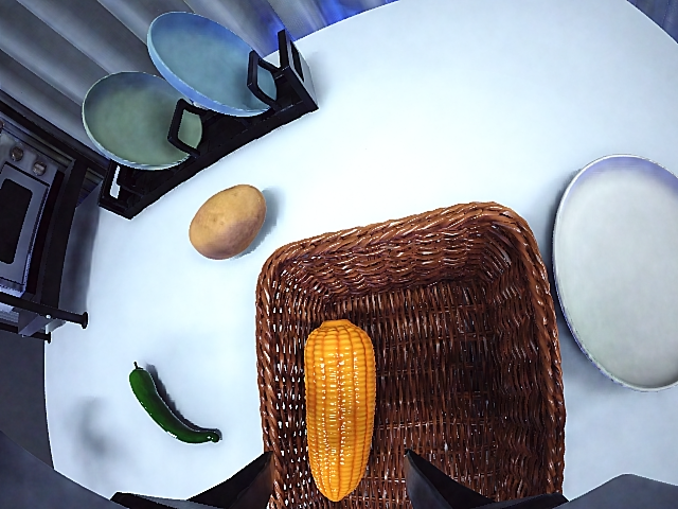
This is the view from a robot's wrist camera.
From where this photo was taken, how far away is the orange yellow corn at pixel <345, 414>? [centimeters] ~16.4 cm.
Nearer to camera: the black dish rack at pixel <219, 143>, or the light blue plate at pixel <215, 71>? The light blue plate.
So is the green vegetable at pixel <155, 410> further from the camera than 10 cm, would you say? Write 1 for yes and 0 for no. 1
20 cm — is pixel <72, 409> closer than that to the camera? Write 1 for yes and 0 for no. 0
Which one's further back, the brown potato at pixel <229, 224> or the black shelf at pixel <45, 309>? The black shelf.
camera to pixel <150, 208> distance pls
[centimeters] ~43.2 cm.
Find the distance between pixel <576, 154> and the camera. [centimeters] ~20.8 cm.
